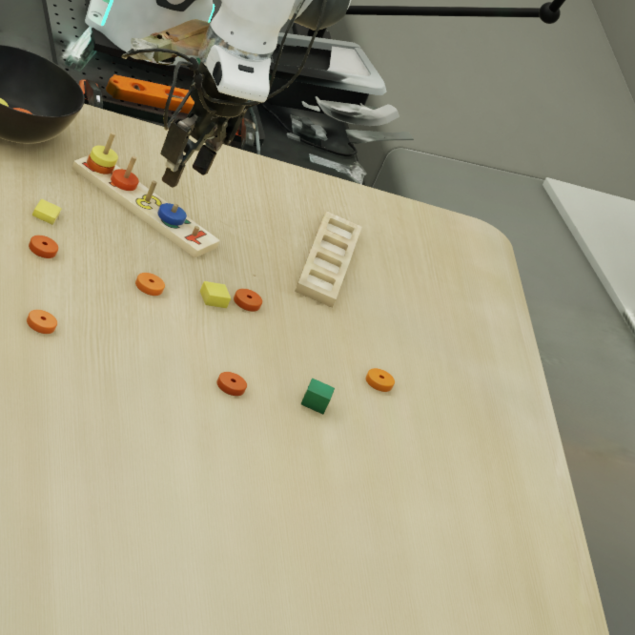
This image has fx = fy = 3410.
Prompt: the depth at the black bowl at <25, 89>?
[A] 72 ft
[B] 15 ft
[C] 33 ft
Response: [B]

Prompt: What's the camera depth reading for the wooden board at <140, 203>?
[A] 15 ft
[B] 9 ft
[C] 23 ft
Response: [A]

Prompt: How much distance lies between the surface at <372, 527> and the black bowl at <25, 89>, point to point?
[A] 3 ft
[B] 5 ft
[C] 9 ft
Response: [A]

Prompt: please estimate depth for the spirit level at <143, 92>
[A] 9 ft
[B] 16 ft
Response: [B]

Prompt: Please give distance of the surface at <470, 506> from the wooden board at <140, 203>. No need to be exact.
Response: 2 ft

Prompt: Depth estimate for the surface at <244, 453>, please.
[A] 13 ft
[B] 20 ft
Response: [A]

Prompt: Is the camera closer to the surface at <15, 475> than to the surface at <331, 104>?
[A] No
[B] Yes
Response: [B]

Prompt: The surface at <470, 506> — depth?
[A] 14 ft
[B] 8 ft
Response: [A]

